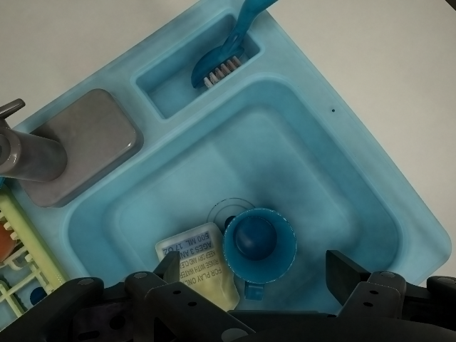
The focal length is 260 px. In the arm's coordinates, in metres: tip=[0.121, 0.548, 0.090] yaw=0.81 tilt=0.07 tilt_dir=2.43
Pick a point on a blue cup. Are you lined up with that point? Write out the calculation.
Blue cup: pixel (252, 256)
Going straight down, the gripper lands at: (243, 238)
Offset right in the image: about 0.009 m
Offset up in the image: about -0.016 m
Image right, in the arm's axes = (cos(yaw), sin(yaw)) = (cos(0.81), sin(0.81)) = (0.689, 0.724)
Image up, in the arm's axes = (-sin(yaw), cos(yaw)) = (-0.724, 0.689)
Move = offset right * image right + offset up * image up = 0.009 * (0.689, 0.724) + (-0.016) * (-0.724, 0.689) = (0.018, -0.005) m
New position = tip + move = (0.121, 0.548) + (0.018, -0.005) = (0.139, 0.543) m
Distance to move = sqrt(0.018^2 + (-0.005)^2) = 0.019 m
Lined up (within 0.02 m)? 0.019 < 0.02, so yes
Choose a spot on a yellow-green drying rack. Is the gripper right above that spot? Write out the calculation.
Yellow-green drying rack: pixel (21, 222)
Going straight down, the gripper lands at: (243, 238)
Offset right in the image: about -0.154 m
Offset up in the image: about 0.021 m
Image right, in the arm's axes = (cos(yaw), sin(yaw)) = (cos(0.81), sin(0.81)) = (0.689, 0.724)
Image up, in the arm's axes = (-sin(yaw), cos(yaw)) = (-0.724, 0.689)
Move = offset right * image right + offset up * image up = -0.154 * (0.689, 0.724) + 0.021 * (-0.724, 0.689) = (-0.121, -0.097) m
New position = tip + move = (0.121, 0.548) + (-0.121, -0.097) = (0.000, 0.451) m
Distance to move = sqrt((-0.121)^2 + (-0.097)^2) = 0.155 m
Lined up (within 0.02 m)? 0.155 >= 0.02, so no
